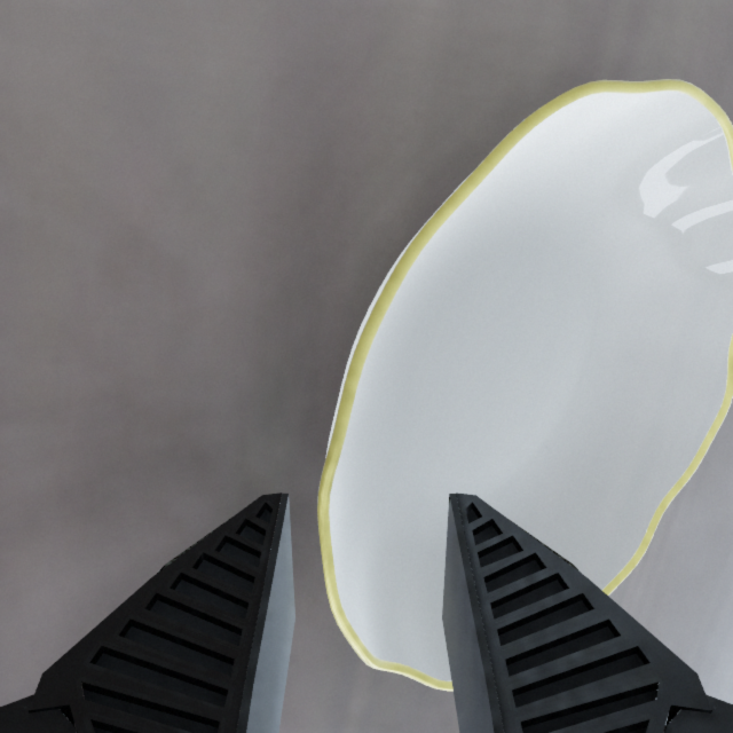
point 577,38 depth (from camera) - 17.6 cm.
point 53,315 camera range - 12.2 cm.
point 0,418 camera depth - 12.2 cm.
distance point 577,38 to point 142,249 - 11.7 cm.
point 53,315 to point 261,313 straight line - 4.0 cm.
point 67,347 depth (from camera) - 12.5 cm.
